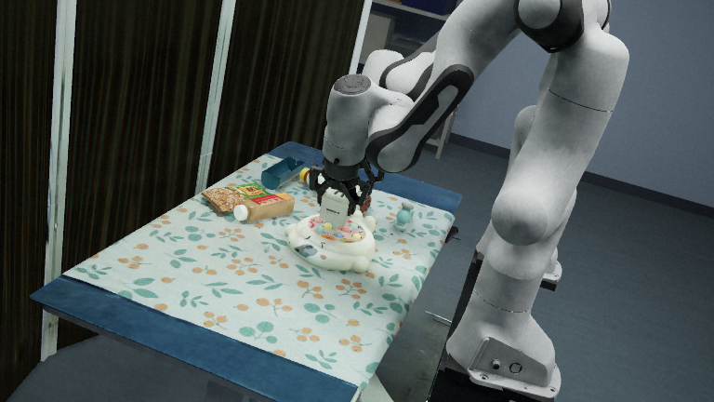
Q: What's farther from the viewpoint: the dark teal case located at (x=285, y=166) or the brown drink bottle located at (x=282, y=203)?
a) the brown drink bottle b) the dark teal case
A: b
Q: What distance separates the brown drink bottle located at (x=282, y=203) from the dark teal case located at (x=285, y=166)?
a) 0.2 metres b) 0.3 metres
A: b
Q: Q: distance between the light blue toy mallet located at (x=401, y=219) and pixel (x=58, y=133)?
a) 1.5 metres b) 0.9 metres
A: b
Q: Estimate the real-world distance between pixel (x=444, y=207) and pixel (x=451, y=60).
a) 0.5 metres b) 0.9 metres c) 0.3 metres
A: b
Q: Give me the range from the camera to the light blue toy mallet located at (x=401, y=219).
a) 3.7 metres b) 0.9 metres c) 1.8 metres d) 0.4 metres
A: c
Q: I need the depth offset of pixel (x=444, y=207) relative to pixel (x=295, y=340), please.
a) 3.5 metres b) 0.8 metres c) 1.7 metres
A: b
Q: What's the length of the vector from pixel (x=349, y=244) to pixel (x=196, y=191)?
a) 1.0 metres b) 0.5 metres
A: a
